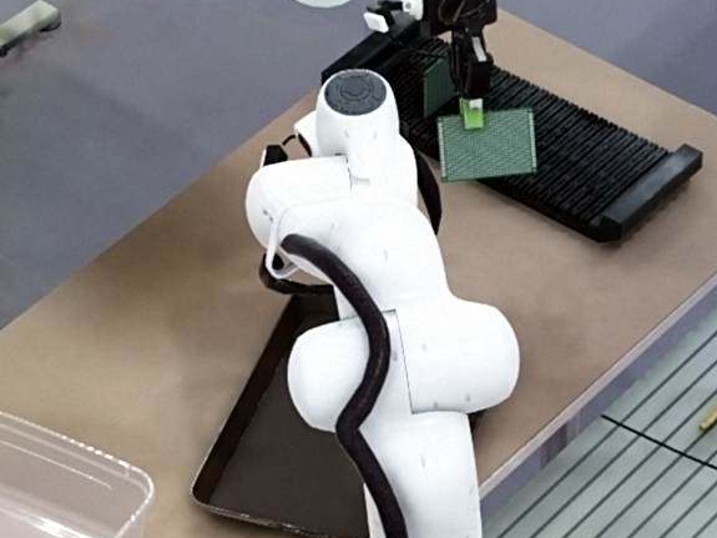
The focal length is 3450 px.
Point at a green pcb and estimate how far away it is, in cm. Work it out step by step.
Position in the image: (511, 137)
Edges: (439, 149), (534, 139)
Size in the image = sqrt((534 - 439)**2 + (149 - 139)**2) = 96 px
Actual size ~ 12.0 cm
Depth = focal length * actual size / size in the image = 3450 * 12.0 / 96 = 431.2 cm
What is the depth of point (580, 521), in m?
4.129
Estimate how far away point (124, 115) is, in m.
5.948
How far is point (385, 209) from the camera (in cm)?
341.3
